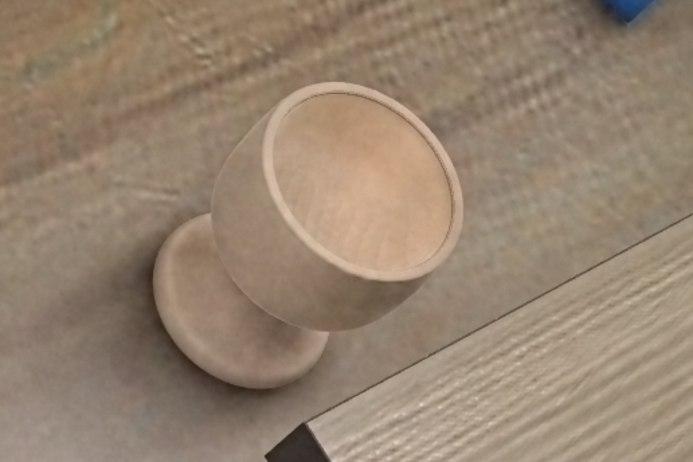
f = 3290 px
longest extent of the wooden egg cup at (x=383, y=192):
72 mm
camera range to the wooden egg cup at (x=383, y=192):
700 mm
width of the wooden egg cup at (x=383, y=192) in scene:
45 mm
